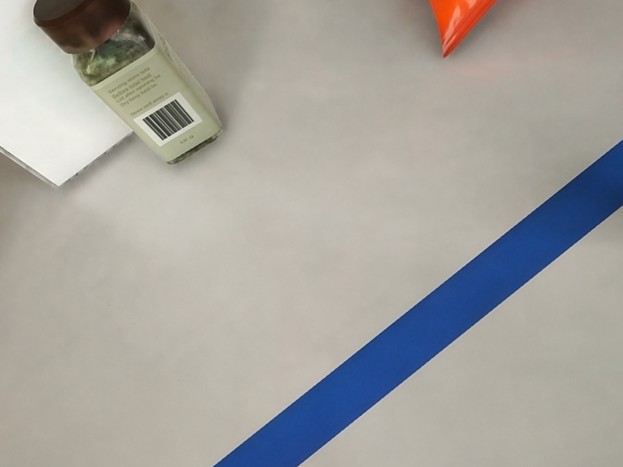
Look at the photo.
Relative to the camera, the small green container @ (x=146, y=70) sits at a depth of 28 centimetres.
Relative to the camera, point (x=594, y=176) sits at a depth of 22 centimetres.
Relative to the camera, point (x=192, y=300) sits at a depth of 28 centimetres.
